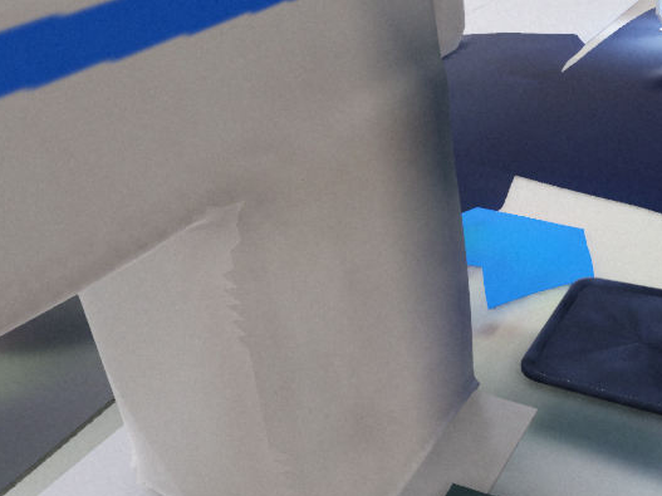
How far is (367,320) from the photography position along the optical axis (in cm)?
26.1

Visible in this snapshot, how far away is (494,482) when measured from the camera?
0.297 meters

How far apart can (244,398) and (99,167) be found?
0.112m

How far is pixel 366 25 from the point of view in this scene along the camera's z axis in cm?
24.3

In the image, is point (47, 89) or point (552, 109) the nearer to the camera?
point (47, 89)

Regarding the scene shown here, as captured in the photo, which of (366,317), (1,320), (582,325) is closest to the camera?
(1,320)

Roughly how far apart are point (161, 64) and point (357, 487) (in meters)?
0.178

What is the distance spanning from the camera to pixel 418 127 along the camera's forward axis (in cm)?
27.6

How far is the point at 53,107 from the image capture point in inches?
6.23

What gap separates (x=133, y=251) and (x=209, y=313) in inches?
2.43

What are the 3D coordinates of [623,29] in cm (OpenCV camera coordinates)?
(36.8, -27.5, 91.4)

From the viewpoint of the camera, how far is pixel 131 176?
0.576ft

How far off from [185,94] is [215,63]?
14 mm

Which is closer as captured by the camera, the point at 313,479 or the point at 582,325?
the point at 313,479

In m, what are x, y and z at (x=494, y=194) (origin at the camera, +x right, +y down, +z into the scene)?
(0.121, -0.040, 0.540)

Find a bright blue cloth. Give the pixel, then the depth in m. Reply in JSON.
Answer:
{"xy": [542, 255], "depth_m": 0.451}

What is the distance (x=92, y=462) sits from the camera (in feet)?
1.124

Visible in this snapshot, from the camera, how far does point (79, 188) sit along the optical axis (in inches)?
6.51
